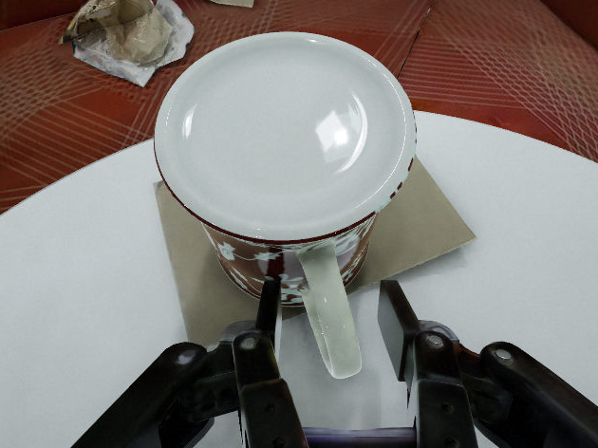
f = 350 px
the crumpled paper at (x=116, y=25) distance from the red floral mug at (x=306, y=199): 773 mm
straight-line distance the spot at pixel (x=578, y=167) to the spot at pixel (x=146, y=202): 275 mm
the spot at pixel (x=186, y=75) to the spot at pixel (x=478, y=405) straight line: 149 mm
the crumpled paper at (x=116, y=25) range from camera: 681 mm
